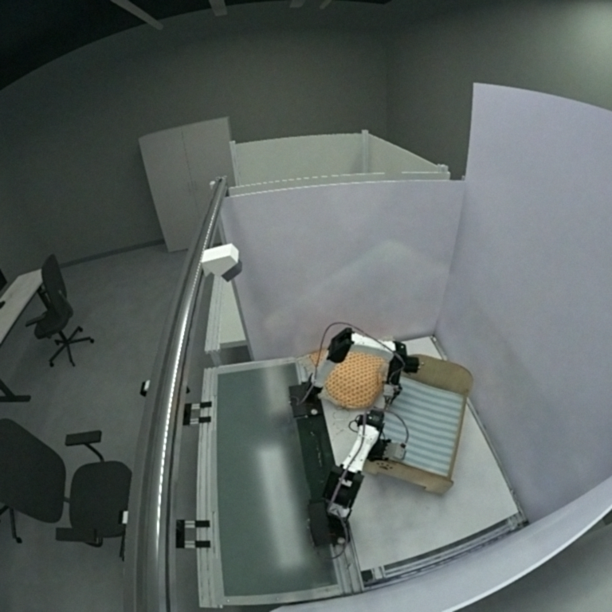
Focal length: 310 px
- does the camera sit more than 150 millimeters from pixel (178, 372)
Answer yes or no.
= yes
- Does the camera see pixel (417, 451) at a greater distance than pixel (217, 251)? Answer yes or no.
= yes
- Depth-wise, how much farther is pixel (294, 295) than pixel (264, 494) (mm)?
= 335
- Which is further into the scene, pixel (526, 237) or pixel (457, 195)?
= pixel (457, 195)
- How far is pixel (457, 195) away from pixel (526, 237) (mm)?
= 429
